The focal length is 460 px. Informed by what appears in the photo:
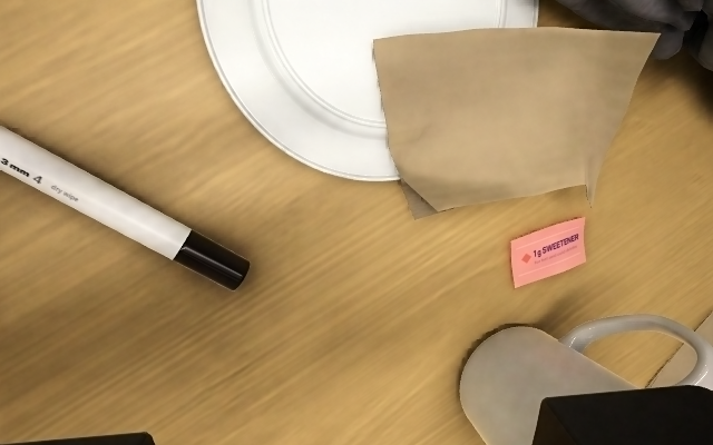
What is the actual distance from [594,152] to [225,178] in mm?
206

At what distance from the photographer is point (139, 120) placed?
227 mm

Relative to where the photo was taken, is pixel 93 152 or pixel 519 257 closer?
pixel 93 152

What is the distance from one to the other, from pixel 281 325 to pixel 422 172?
121mm

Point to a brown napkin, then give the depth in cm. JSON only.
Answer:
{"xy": [556, 98], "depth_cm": 24.6}

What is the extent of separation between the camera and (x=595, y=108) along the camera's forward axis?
0.250 metres

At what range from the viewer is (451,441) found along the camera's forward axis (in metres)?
0.320

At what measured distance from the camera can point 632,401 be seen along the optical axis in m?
0.048

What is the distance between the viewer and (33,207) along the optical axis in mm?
223

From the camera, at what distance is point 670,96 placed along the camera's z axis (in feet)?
1.005

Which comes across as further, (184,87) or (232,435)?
(232,435)

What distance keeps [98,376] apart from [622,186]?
1.131ft

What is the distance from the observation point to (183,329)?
255 mm

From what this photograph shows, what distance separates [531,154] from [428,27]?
8.9 centimetres

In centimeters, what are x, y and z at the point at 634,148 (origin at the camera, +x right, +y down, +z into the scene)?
(18.7, -5.0, 30.8)

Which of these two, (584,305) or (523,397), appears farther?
(584,305)

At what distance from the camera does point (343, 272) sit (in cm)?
27.2

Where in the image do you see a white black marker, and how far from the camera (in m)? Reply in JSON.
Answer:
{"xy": [114, 205], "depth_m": 0.216}

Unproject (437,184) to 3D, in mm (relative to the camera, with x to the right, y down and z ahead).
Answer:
(46, -22, 262)

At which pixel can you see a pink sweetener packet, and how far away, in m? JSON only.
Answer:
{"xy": [537, 260], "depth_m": 0.303}
